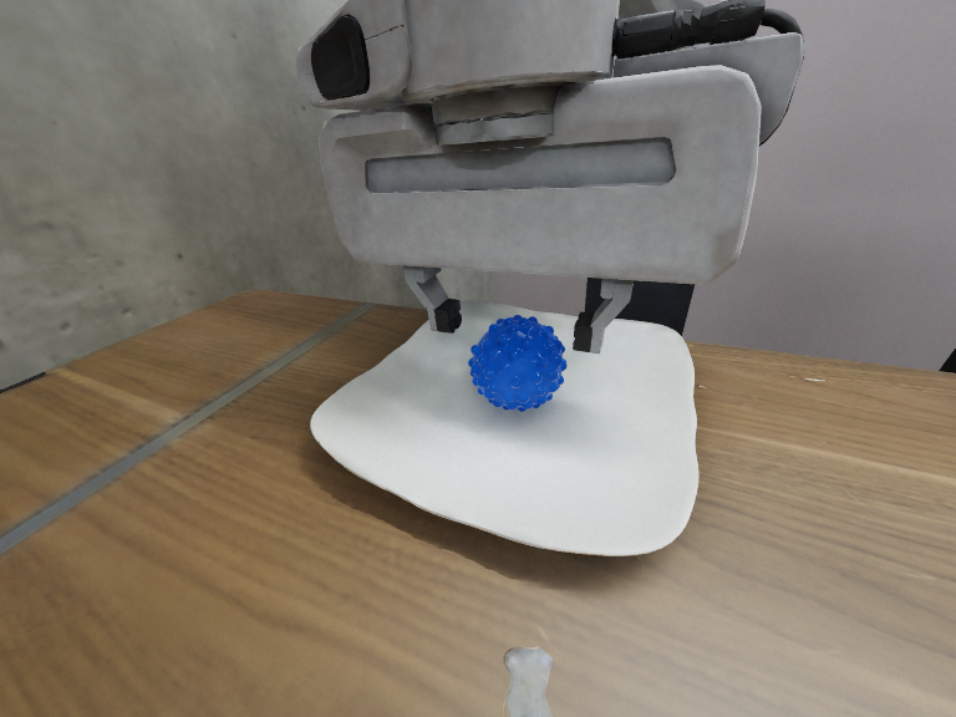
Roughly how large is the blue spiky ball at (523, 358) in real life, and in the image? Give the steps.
Physical span ≈ 5.9 cm
Endpoints: (488, 399), (551, 327)
Apparent span = √((551 - 488)² + (399 - 327)²) = 96 px
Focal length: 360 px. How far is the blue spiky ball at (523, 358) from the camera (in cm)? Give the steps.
Depth = focal length × physical span / apparent span = 360 × 5.9 / 96 = 22.1 cm
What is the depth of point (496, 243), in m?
0.172
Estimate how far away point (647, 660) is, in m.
0.124
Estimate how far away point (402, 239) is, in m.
0.192
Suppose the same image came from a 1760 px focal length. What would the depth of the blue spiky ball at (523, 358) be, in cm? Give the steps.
Depth = focal length × physical span / apparent span = 1760 × 5.9 / 96 = 108.2 cm
